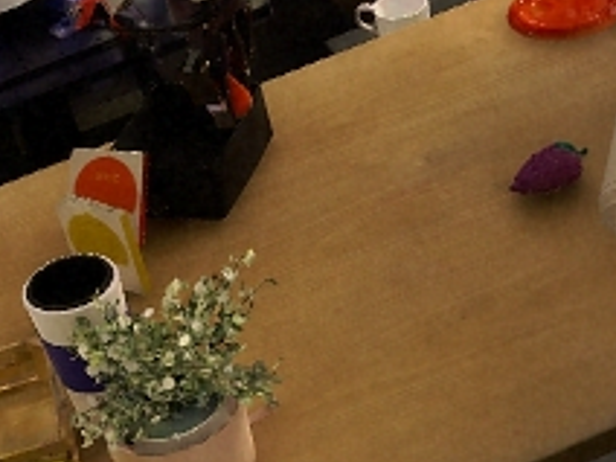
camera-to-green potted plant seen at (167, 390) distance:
1.55 meters
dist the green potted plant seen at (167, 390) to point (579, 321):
0.40 meters
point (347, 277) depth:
1.84 meters
